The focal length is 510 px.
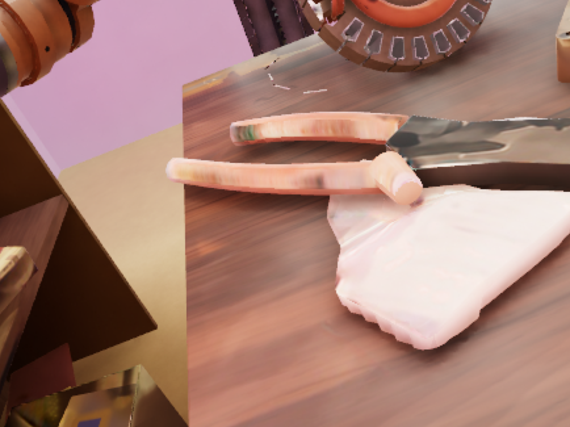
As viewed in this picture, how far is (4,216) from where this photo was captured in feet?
4.044

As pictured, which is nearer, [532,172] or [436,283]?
[436,283]

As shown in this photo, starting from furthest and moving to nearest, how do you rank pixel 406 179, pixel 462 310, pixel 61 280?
pixel 61 280, pixel 406 179, pixel 462 310

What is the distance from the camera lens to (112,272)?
1373 millimetres

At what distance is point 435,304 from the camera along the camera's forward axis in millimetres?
148

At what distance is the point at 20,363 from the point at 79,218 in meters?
0.519

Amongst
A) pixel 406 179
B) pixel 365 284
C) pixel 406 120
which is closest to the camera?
pixel 365 284

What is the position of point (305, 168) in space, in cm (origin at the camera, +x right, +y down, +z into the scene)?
(0.9, -1.9, 21.7)

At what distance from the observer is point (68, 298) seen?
54.83 inches

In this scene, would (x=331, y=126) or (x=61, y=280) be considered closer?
(x=331, y=126)

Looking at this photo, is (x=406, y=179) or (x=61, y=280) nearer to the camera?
(x=406, y=179)

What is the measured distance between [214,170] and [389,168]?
0.294 feet

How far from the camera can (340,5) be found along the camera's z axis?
27.2cm

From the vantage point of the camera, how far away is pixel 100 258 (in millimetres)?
1342

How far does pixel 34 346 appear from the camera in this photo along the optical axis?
4.780 feet

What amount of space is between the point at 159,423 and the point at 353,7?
929 millimetres

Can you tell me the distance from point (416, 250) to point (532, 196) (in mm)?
44

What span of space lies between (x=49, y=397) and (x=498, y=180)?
1.058m

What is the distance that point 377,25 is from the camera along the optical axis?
27.9 centimetres

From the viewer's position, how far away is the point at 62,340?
1465 millimetres

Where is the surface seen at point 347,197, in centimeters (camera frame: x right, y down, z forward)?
(2.7, -0.7, 21.7)

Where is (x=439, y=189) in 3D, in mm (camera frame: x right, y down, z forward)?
(61, -9, 198)

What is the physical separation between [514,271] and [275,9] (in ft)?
3.253
